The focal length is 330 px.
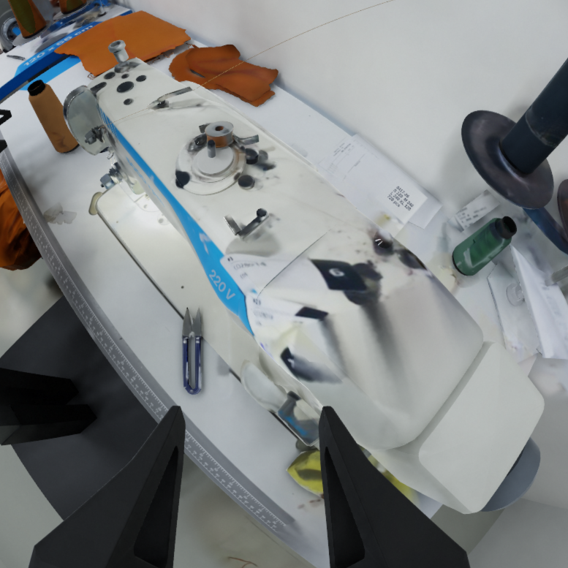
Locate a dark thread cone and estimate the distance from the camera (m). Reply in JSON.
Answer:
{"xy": [557, 122], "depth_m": 0.195}

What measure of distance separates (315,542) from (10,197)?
1.061 meters

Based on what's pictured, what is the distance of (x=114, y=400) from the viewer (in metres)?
0.788

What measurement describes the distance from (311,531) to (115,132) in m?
0.478

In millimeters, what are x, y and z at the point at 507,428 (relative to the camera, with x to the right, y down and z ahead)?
(153, 99, 173)

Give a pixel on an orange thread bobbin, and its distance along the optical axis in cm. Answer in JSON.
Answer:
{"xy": [211, 131], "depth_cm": 20.4}

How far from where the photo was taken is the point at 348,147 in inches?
19.96

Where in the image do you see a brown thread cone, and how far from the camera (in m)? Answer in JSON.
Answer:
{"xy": [49, 118], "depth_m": 0.379}

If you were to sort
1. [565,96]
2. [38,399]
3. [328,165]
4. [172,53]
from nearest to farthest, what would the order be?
[565,96] → [328,165] → [172,53] → [38,399]

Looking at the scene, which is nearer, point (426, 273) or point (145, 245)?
point (426, 273)

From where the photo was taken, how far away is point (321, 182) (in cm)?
22.2

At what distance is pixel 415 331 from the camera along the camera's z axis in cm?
19.1

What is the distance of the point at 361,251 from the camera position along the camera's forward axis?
0.676 feet

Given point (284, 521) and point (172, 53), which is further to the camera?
point (172, 53)

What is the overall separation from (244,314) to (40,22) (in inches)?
38.05

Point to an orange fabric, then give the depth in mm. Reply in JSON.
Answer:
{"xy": [251, 88], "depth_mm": 516}

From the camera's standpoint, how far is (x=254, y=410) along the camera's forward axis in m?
0.368

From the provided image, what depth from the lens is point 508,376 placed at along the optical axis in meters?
0.184

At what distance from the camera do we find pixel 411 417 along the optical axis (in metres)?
0.175

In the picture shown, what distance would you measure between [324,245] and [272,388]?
0.570 feet

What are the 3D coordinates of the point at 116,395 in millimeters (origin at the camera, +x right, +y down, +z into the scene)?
(-459, 318, 793)

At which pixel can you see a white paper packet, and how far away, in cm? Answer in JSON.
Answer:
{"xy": [527, 333], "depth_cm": 43.1}
